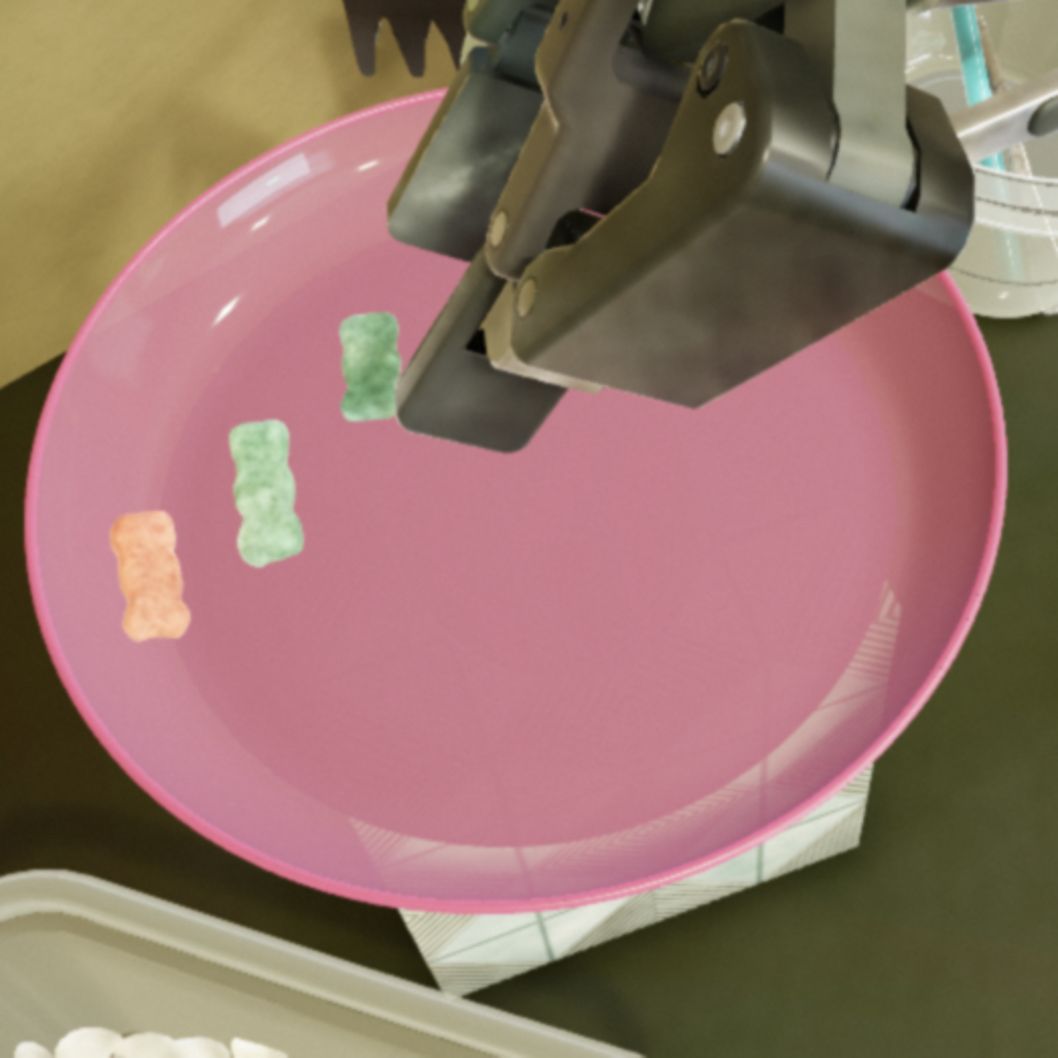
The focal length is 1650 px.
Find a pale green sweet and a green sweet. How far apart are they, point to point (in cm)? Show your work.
Pale green sweet: at (268, 507), depth: about 32.3 cm
Green sweet: at (363, 361), depth: about 34.2 cm
Gap across the image: about 3.4 cm
Depth gap = 34.2 - 32.3 = 1.9 cm
Total distance = sqrt(gap across the image^2 + depth gap^2) = sqrt(3.4^2 + 1.9^2) = 3.9 cm
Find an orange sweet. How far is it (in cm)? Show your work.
Position in the image: (155, 536)
Edge pixels: (120, 580), (180, 571)
Span in pixels = sqrt((180 - 120)^2 + (580 - 571)^2) = 61 px
Real span: about 1.1 cm
Distance from the camera = focal length * real span / span in pixels = 1650 * 1.1 / 61 = 29.8 cm
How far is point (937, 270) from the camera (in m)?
0.173
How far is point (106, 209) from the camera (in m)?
0.491
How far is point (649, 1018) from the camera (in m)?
0.402
